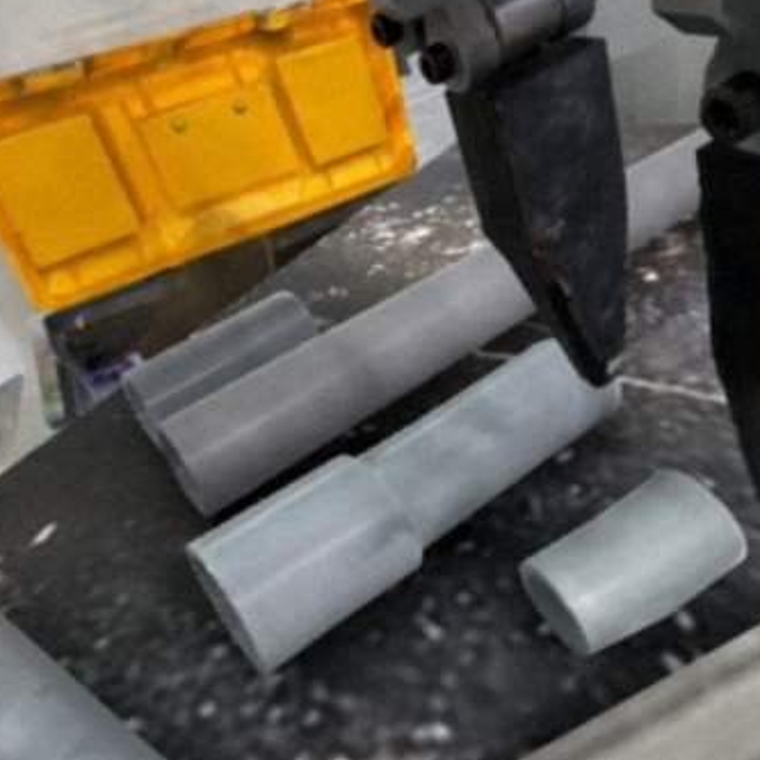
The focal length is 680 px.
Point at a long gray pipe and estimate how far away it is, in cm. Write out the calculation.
Location: (325, 384)
Edge pixels: (321, 335), (370, 415)
Size in pixels = √((370 - 321)² + (415 - 335)²) = 94 px
Real size ≈ 2.6 cm
Depth = focal length × real size / size in pixels = 680 × 2.6 / 94 = 18.8 cm
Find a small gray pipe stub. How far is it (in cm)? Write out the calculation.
Location: (601, 589)
Edge pixels: (545, 621), (723, 504)
Size in pixels = √((723 - 545)² + (621 - 504)²) = 213 px
Real size ≈ 4.0 cm
Depth = focal length × real size / size in pixels = 680 × 4.0 / 213 = 12.8 cm
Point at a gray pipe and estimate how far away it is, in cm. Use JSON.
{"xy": [275, 546], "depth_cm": 12.8}
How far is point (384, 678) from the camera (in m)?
0.129
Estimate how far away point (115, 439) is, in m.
0.216
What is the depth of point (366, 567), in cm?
13.2
